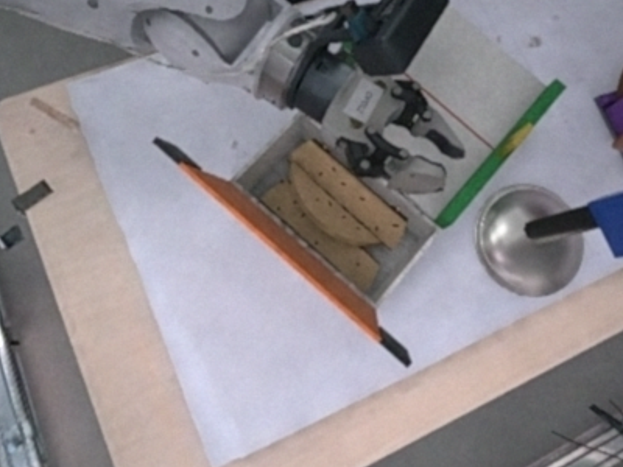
| point [619, 405]/the box located at [256, 178] farther from lens | Point [619, 405]. |
| the tan speckled slab located at [337, 186] distance to camera | 48.2 centimetres. |
| the box located at [256, 178] to point [435, 207] straight line | 21.4 centimetres. |
| point [229, 277] range from camera | 49.2 centimetres. |
